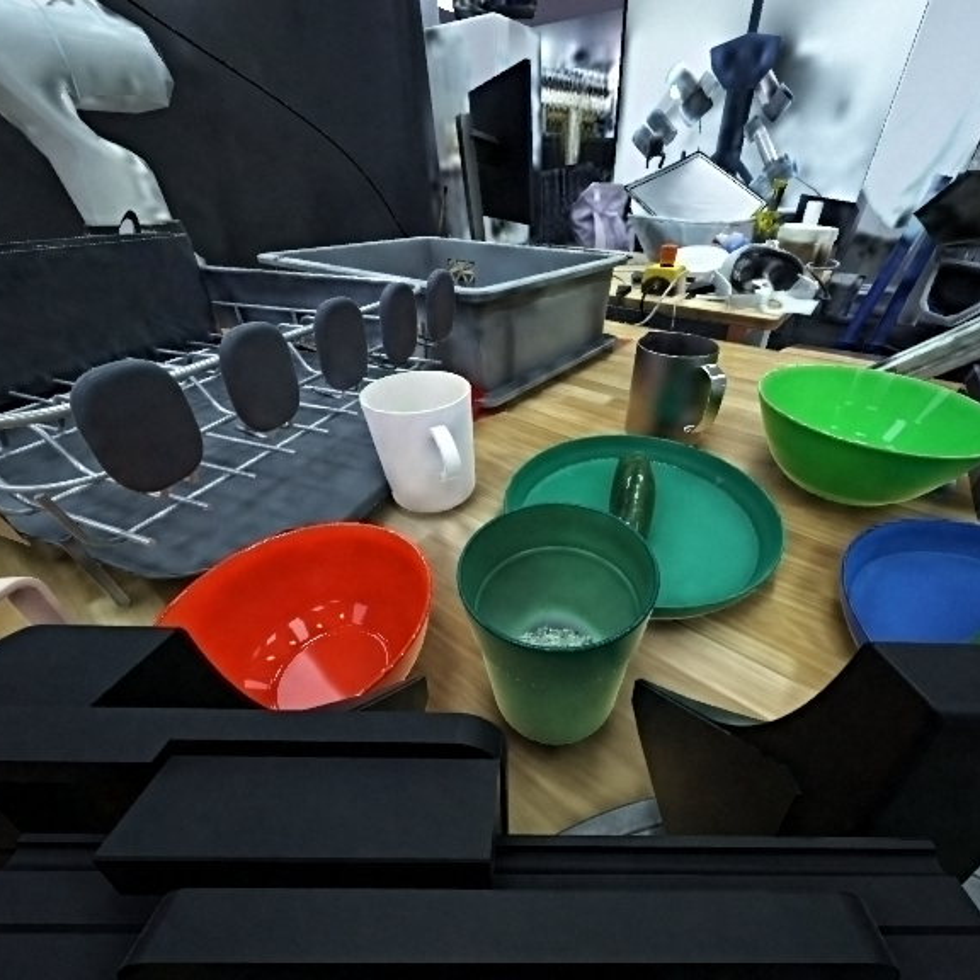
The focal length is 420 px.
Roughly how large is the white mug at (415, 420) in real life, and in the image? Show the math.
Actual size ~ 10.4 cm
Edge pixels: (413, 371), (421, 511)
Apparent size = sqrt((421 - 413)**2 + (511 - 371)**2) = 140 px
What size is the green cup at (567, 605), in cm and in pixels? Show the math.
Actual size ~ 9.6 cm
Edge pixels: (533, 503), (605, 720)
Apparent size = sqrt((605 - 533)**2 + (720 - 503)**2) = 229 px
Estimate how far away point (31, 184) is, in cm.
82.6
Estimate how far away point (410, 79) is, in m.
1.33
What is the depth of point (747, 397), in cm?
48.6
